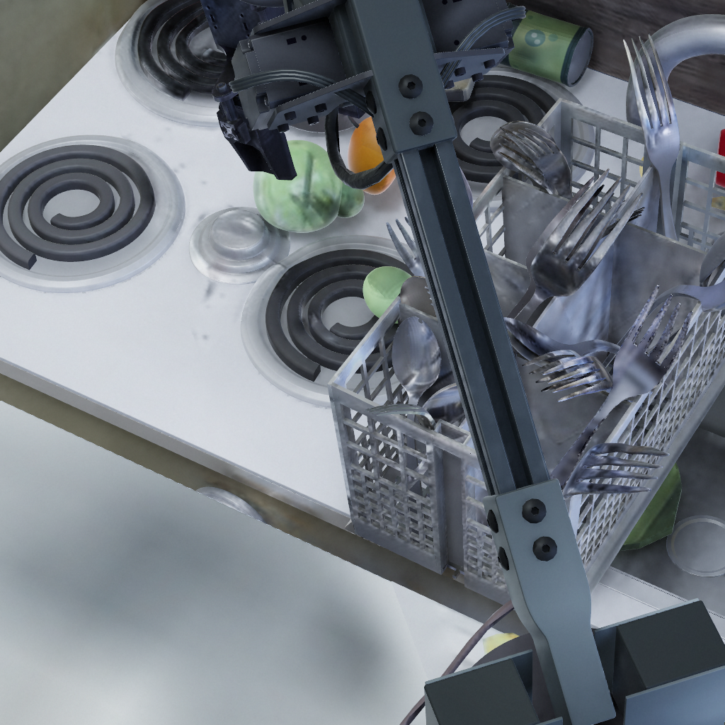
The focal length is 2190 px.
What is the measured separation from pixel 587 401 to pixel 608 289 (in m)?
0.118

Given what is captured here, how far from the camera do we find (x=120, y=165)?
1328mm

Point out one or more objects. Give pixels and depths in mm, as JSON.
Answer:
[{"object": "silver cutlery", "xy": [557, 280], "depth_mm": 1081}, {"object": "silver fork", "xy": [604, 372], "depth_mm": 1063}]

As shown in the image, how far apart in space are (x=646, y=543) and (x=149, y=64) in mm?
444

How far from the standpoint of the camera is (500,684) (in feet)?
2.571

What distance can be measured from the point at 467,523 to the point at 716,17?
0.293m

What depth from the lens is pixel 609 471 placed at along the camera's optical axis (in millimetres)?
981

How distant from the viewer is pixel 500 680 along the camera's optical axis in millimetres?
785

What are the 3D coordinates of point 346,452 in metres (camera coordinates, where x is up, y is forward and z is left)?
(-0.045, 1.103, 0.008)

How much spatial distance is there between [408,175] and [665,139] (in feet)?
1.284

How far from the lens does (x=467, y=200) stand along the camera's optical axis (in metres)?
0.793

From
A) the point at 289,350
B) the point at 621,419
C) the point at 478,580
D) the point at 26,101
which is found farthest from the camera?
the point at 26,101

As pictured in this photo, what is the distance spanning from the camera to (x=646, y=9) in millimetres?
1323

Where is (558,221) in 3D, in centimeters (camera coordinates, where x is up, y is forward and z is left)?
(6.9, 107.3, -9.6)

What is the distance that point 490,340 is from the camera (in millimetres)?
795

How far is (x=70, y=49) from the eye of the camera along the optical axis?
1382mm

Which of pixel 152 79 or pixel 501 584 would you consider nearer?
pixel 501 584

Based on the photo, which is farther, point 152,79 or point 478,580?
point 152,79
